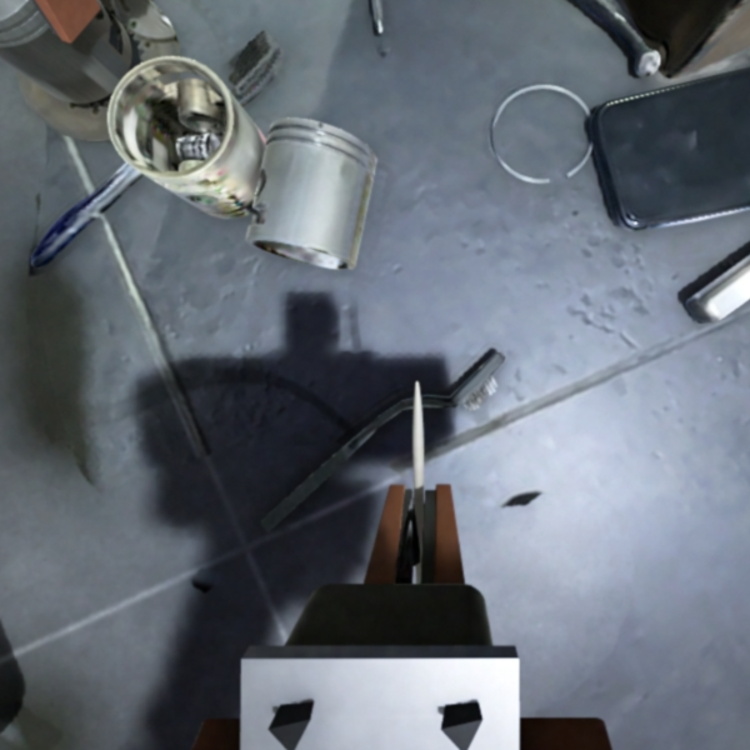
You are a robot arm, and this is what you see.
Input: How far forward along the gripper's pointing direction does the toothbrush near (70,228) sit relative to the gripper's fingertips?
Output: Approximately 16.4 centimeters
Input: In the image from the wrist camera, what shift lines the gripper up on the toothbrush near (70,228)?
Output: 20.6 centimeters to the left / 5.9 centimeters up
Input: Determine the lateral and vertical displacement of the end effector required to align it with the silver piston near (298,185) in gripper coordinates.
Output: 6.2 centimeters to the left / 8.4 centimeters up
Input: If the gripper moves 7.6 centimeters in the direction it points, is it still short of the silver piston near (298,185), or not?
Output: Yes
